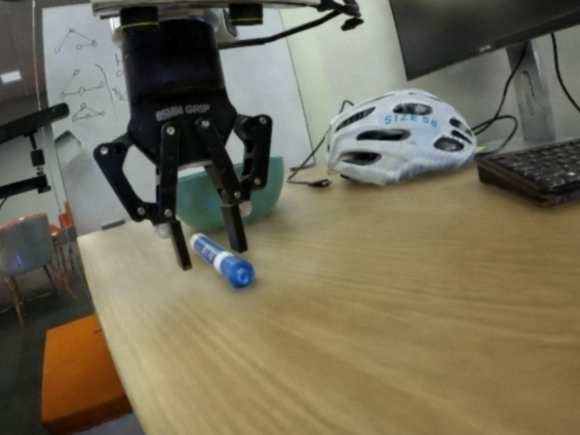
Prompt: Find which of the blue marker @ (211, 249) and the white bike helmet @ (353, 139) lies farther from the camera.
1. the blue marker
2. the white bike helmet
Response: 2

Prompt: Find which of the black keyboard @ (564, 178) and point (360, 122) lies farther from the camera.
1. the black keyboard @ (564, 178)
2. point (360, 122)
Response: 2

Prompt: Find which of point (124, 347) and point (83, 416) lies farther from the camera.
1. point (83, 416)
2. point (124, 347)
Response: 1

